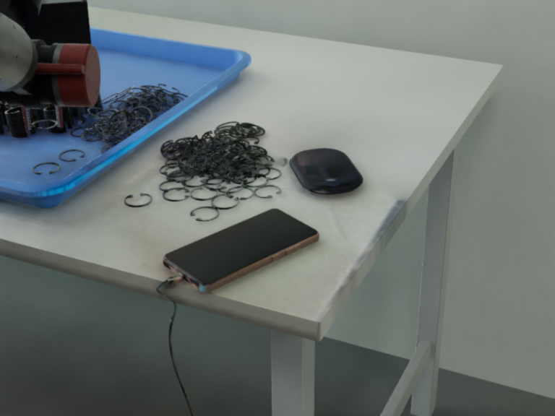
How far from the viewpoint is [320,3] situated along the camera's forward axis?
1.751 m

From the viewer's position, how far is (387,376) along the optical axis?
1.990m

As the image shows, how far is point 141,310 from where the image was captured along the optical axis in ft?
7.252

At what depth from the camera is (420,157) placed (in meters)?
1.268

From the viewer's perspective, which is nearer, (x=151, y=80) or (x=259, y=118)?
(x=259, y=118)

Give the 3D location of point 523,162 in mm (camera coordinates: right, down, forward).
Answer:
(451, -84, 1719)

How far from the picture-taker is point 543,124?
5.482 ft

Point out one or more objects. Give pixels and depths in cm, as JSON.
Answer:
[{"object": "phone charging cable", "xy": [178, 277], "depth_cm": 100.0}, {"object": "dark rounded case", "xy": [316, 170], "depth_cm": 120.5}]

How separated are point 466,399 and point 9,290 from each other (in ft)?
3.673

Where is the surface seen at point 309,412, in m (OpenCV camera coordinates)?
(0.039, 0.247, 1.134)

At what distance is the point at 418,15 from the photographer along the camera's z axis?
1.680 m

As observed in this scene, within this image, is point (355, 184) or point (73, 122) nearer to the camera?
point (355, 184)

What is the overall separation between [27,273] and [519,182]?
4.120 feet

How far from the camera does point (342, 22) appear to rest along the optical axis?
5.735 ft

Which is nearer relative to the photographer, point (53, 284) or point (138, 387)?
point (138, 387)

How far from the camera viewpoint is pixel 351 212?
113.6 centimetres

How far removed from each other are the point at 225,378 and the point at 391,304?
15.21 inches

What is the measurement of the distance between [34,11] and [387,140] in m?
0.535
